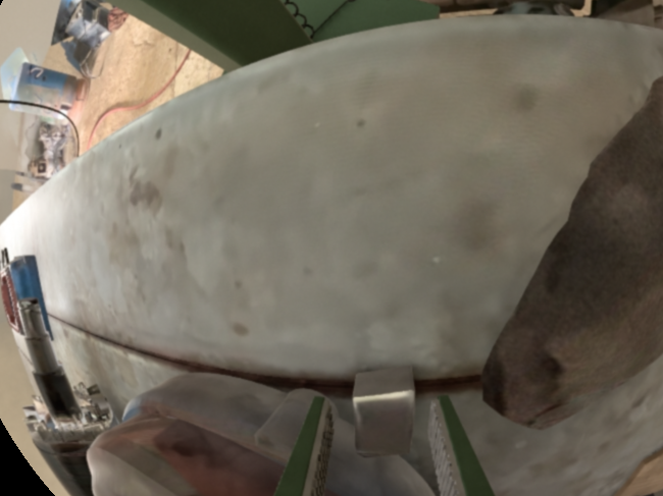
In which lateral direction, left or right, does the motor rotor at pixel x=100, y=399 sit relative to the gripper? Left
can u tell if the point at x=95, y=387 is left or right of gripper Left
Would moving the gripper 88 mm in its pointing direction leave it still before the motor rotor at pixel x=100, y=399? Nope
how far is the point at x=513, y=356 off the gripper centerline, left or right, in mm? Right 62 mm
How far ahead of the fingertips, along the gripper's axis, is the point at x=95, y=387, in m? 0.070 m
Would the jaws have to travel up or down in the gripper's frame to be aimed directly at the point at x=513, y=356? Up
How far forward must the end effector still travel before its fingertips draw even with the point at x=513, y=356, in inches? 0.3 in
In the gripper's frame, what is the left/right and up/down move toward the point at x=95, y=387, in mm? Left 335 mm, down 123 mm
